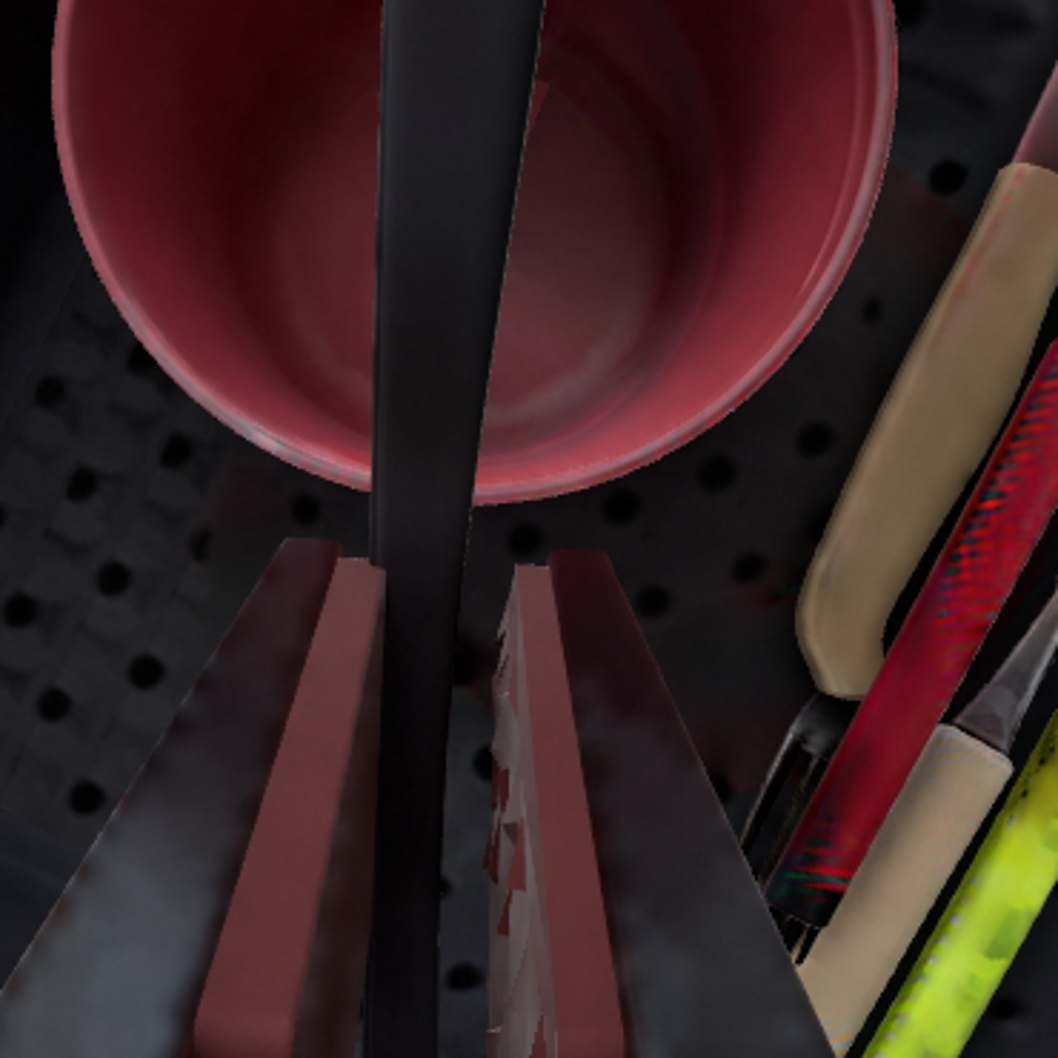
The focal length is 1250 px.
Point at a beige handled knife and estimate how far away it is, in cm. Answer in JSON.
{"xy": [1030, 201], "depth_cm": 21.2}
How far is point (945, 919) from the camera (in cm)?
22.5
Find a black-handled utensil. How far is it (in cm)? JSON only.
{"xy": [458, 147], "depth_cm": 7.0}
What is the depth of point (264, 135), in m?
0.22
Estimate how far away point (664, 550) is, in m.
0.23
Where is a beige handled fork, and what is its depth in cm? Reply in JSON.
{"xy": [876, 930], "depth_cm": 22.1}
